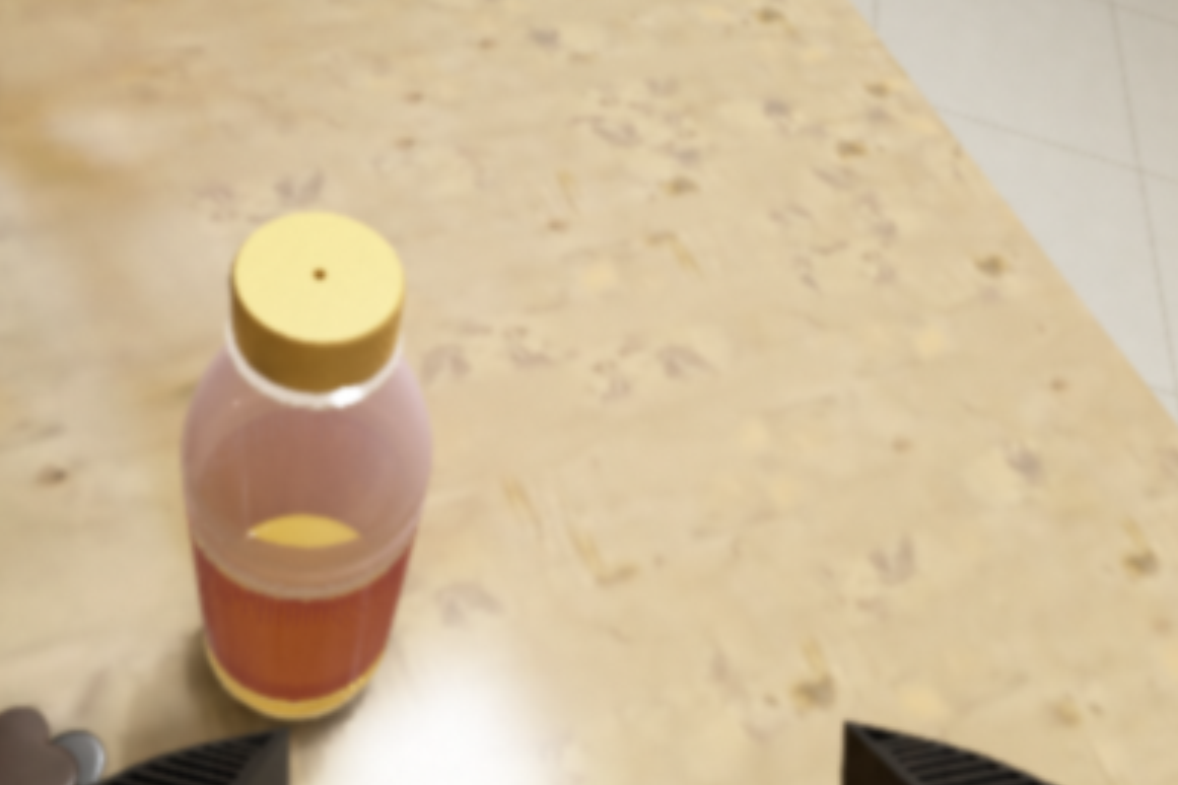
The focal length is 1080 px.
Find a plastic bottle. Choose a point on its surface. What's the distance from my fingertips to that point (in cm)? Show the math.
Where the fingertips would meet: pixel (561, 782), depth: about 16.3 cm
Plastic bottle: pixel (324, 491), depth: about 20.9 cm
Forward = object depth - fingertip depth = 20.9 - 16.3 = 4.6 cm
Right of the fingertips: about -4.4 cm
Down from the fingertips: about -4.0 cm
Total distance = sqrt(forward^2 + right^2 + down^2) = sqrt(4.6^2 + (-4.4)^2 + (-4.0)^2) = 7.5 cm
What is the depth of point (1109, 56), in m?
1.683
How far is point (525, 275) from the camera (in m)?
0.436
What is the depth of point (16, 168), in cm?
41.4
